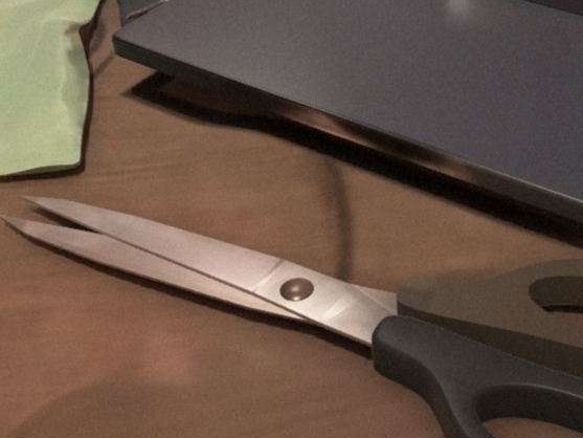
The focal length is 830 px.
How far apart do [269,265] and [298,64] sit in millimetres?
90

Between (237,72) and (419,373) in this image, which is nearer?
(419,373)

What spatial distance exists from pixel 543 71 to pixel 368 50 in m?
0.062

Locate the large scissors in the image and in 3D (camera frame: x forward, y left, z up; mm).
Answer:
[503, 329], at (197, -51, -27)

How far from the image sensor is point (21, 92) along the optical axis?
0.322m

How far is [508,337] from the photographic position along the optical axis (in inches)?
7.80

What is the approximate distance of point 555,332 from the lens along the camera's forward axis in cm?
19.4

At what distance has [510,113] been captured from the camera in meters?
0.261

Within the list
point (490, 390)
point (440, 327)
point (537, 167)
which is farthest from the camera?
point (537, 167)

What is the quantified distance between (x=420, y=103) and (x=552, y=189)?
2.25 inches

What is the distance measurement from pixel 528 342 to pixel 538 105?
98mm

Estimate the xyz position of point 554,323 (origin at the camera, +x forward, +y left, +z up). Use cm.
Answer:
(19.6, -6.3, -2.5)

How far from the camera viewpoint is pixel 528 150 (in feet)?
0.809

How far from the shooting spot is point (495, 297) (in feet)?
0.674

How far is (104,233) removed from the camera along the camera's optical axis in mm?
252

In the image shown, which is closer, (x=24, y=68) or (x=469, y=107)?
(x=469, y=107)

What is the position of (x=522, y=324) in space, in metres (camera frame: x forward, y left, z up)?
(0.197, -0.056, -0.025)

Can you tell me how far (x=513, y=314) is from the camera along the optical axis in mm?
200
